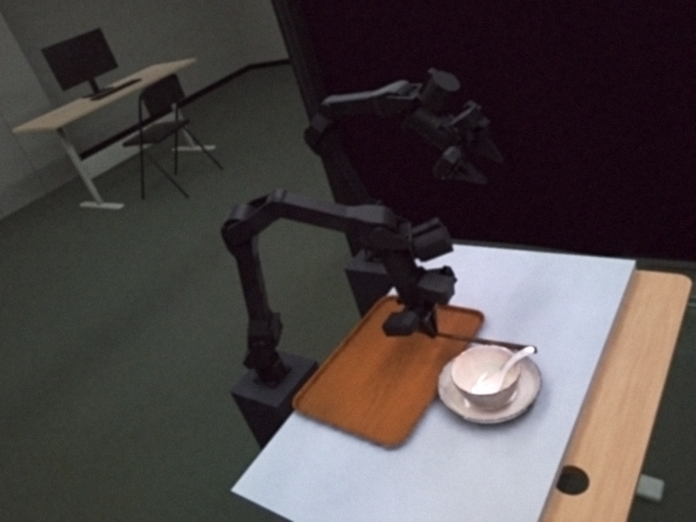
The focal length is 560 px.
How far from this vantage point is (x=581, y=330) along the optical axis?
107.1 centimetres

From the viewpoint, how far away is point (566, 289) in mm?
1180

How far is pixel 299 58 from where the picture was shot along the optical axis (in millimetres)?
2269

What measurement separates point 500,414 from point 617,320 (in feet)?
1.12

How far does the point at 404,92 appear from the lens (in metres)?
1.16

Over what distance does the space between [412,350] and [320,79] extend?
1.54m

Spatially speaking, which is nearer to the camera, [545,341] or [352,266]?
[545,341]

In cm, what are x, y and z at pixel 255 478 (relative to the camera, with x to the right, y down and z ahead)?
(-16.3, 38.3, 99.3)

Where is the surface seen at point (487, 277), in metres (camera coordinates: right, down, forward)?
(0.320, 0.038, 1.292)

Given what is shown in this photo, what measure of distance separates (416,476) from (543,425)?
221mm

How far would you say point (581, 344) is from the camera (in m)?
1.04

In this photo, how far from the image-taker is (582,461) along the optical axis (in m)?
0.87

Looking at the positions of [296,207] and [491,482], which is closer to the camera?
[491,482]

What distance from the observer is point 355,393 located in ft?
3.59

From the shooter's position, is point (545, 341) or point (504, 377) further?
point (545, 341)

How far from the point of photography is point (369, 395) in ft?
3.54

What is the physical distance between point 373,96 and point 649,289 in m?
0.69
